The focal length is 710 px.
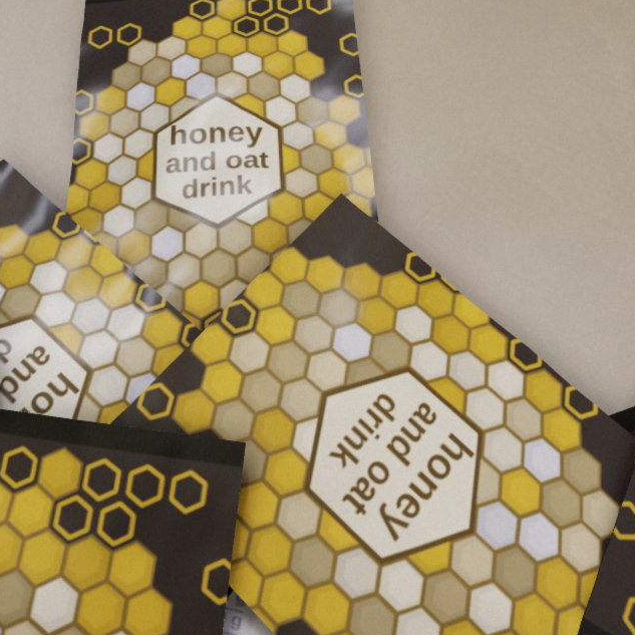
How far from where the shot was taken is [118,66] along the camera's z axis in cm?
17.8

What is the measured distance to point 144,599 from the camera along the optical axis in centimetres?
13.3

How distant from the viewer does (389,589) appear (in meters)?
0.140

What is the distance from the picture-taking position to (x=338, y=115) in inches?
6.96

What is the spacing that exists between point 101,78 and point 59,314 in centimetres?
6.7

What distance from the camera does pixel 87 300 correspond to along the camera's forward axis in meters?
0.156

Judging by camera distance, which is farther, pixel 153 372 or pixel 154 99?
pixel 154 99

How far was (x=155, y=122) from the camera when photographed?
0.173 metres

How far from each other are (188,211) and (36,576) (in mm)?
81

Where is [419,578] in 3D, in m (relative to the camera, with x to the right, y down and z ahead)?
(0.018, 0.046, 0.141)

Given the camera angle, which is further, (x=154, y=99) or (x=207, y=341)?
(x=154, y=99)

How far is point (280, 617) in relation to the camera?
0.457 feet

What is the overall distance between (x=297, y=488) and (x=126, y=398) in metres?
0.039

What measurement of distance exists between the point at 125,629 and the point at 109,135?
11.0 cm

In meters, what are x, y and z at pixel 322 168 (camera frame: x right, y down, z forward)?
(0.001, -0.037, 0.172)

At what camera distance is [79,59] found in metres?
0.179

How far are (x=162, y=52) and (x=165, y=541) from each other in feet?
0.389

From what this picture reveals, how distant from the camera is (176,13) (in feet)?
0.601

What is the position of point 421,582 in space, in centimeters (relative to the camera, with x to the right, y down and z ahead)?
(1.8, 4.7, 14.1)

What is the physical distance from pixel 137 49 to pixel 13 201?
0.054 meters

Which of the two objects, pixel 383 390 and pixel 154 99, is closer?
pixel 383 390
